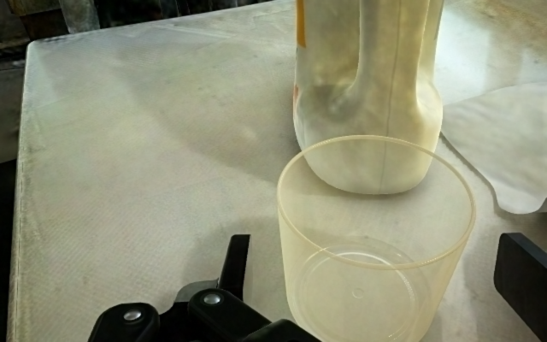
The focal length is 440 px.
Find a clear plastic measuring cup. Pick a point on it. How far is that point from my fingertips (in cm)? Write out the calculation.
Where the fingertips would meet: pixel (366, 242), depth ~ 16.8 cm
Clear plastic measuring cup: pixel (394, 239), depth ~ 19.8 cm
Ahead = object depth - fingertip depth = 19.8 - 16.8 = 3.0 cm
Right of the fingertips ~ 1.9 cm
Down from the fingertips ~ 0.4 cm
Total distance = sqrt(ahead**2 + right**2 + down**2) = sqrt(3.0**2 + 1.9**2 + 0.4**2) = 3.6 cm
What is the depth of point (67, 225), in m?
0.22
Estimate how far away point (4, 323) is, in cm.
124.2
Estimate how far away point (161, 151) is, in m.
0.27
